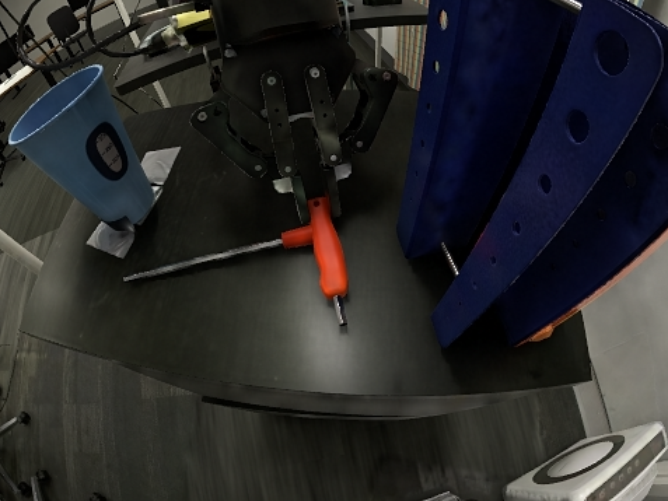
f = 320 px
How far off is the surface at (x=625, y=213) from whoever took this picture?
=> 8.6 cm
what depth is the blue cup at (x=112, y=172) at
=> 20.1 cm
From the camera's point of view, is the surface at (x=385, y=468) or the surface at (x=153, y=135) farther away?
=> the surface at (x=385, y=468)
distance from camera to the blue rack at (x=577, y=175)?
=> 6.4 cm
